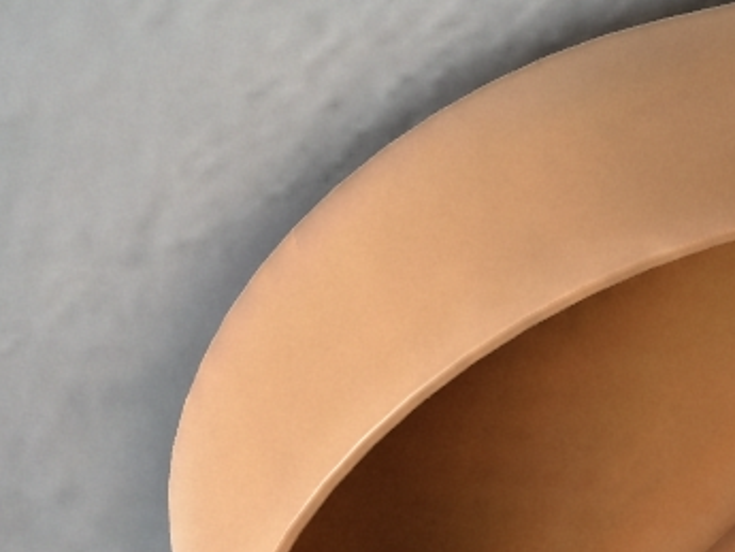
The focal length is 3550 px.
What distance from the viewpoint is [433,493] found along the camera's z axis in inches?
17.07

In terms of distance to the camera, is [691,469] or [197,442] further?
[691,469]

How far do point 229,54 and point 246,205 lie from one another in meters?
0.03

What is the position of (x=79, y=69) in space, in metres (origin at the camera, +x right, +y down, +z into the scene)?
(-0.031, -0.022, 0.382)

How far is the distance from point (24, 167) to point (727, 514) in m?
0.11

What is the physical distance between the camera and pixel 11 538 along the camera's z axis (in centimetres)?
44.0

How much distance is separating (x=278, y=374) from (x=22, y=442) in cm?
4.9

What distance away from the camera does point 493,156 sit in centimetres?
38.4

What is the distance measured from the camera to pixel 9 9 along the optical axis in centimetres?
37.3

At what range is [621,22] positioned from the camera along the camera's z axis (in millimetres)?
401

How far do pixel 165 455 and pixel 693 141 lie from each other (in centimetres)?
9.1

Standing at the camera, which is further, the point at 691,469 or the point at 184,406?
the point at 691,469

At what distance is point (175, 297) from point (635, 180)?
0.217 ft

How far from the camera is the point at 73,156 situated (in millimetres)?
392

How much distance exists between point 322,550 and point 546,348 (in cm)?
3.9

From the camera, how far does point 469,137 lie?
1.272 ft

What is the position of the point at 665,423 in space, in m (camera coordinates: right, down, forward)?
(0.037, 0.018, 0.437)

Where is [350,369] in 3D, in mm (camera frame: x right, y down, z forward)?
(-2, 10, 379)

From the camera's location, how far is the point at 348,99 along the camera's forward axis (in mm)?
398

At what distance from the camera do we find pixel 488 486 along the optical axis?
17.15 inches
